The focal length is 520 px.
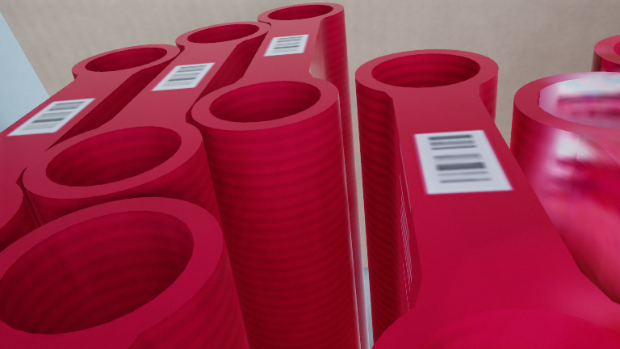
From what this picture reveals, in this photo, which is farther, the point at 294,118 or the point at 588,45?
the point at 588,45

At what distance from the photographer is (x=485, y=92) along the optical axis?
0.136 meters

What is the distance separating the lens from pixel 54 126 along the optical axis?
140 millimetres

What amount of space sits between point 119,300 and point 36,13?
24.3 centimetres

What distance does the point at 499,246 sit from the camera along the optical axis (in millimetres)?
76

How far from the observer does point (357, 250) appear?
0.947 ft

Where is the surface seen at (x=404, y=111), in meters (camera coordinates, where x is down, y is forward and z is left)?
(-0.015, 0.123, -0.022)

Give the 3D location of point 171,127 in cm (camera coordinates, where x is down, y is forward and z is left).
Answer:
(-1.2, 13.1, 3.5)

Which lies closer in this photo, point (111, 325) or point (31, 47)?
point (111, 325)

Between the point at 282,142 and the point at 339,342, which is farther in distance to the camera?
the point at 339,342

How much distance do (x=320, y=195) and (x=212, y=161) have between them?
0.095ft

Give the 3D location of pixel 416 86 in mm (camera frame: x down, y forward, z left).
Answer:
(-28, 167, -34)

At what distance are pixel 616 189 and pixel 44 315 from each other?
104 mm

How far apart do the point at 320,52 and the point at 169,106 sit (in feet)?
0.264

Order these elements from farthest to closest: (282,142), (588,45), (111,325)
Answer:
(588,45) → (282,142) → (111,325)

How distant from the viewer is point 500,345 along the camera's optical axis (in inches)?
2.67

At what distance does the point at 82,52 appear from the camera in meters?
0.306

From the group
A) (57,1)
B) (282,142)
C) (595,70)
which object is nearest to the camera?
(282,142)

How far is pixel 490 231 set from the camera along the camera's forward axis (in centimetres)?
7.9

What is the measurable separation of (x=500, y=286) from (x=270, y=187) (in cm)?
7.2

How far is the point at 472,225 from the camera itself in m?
0.081

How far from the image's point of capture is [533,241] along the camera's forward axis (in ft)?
0.248

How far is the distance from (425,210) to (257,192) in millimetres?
56
